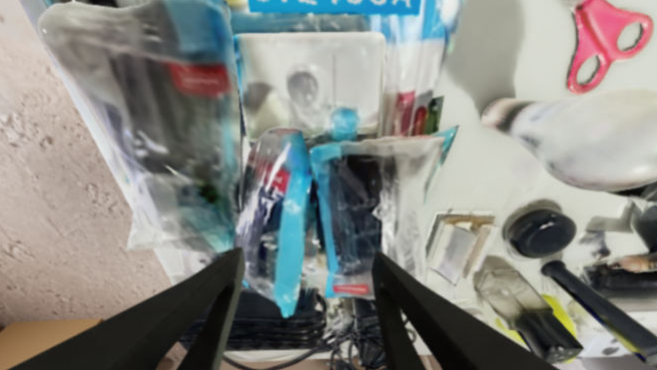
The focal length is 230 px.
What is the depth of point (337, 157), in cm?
16.7
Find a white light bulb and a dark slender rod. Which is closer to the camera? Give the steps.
White light bulb: pixel (567, 147), depth ≈ 12.1 cm
Dark slender rod: pixel (602, 314), depth ≈ 23.0 cm
Depths: 12.1 < 23.0
Closer to the camera: white light bulb
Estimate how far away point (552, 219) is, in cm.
23.1
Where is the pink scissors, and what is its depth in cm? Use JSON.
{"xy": [596, 40], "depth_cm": 17.2}
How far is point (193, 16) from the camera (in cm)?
13.2
